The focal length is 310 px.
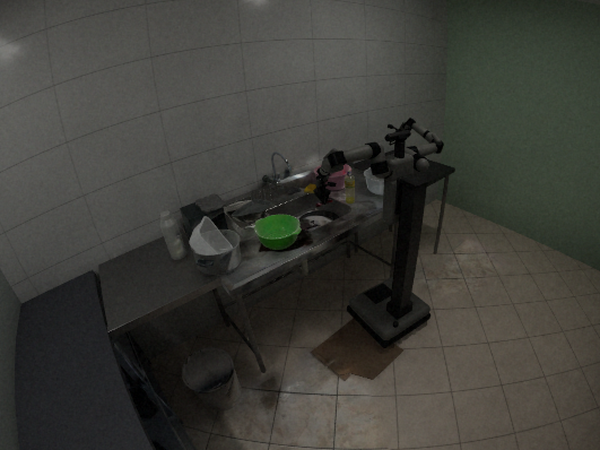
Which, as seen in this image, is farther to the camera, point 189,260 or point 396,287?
point 396,287

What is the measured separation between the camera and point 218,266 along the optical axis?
1456mm

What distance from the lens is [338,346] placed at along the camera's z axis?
2122 millimetres

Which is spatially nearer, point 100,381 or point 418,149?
point 100,381

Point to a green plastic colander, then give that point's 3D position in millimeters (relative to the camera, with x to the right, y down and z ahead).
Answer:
(278, 227), at (-122, 16, 1741)

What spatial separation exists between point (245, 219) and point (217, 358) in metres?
0.885

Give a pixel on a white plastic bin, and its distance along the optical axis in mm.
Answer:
(209,239), 1609 mm

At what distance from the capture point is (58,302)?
1.354m

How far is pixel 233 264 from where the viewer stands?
1503 mm

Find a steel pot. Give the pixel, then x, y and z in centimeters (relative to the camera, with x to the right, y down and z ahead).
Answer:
(220, 267), at (-38.9, 20.7, 146.3)

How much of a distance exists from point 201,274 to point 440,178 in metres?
1.950

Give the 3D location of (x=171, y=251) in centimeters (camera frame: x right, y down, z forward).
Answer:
(-71.2, 14.6, 159.0)

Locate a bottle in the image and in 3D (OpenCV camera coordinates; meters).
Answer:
(171, 242), at (-0.696, 0.095, 1.556)

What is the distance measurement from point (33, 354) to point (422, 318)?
251.0 centimetres

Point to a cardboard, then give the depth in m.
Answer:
(368, 354), 2.025 m

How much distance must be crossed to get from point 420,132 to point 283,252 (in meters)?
1.254

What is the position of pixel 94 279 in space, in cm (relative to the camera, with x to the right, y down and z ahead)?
(-122.5, 32.4, 152.2)

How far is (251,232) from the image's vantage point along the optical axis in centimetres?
176.7

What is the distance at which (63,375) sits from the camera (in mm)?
947

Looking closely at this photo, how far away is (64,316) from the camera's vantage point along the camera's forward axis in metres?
1.263

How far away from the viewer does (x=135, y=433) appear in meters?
0.774
